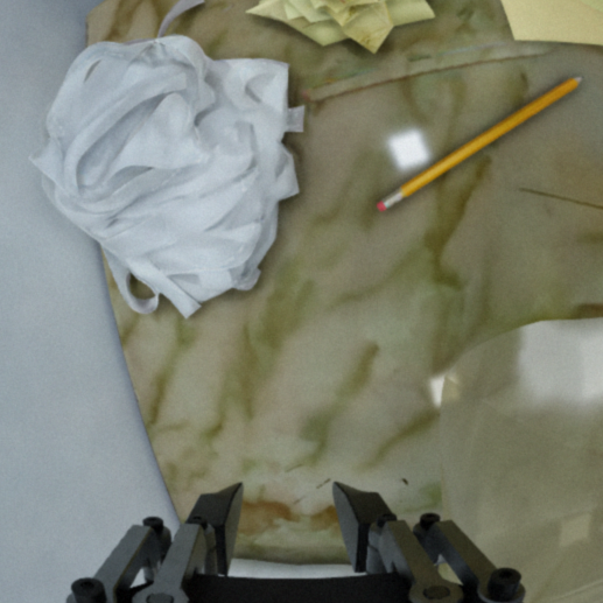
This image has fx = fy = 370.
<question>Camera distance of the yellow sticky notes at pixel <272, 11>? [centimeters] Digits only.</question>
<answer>21.1</answer>
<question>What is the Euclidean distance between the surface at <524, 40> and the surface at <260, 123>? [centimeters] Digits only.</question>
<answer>20.4</answer>
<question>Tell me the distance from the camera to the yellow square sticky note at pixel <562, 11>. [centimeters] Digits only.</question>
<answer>16.2</answer>
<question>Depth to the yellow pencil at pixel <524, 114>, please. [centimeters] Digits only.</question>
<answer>18.9</answer>
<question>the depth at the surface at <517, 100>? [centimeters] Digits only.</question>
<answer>19.4</answer>
